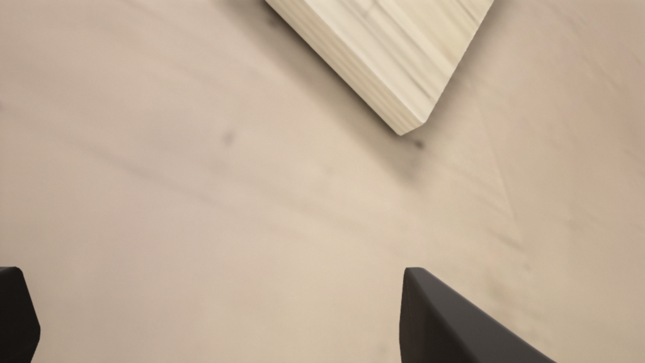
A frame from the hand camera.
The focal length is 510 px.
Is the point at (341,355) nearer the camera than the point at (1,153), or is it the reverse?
The point at (1,153).
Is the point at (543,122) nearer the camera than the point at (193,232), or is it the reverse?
The point at (193,232).
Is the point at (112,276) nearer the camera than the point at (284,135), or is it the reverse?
The point at (112,276).
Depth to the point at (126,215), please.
17.9 centimeters.
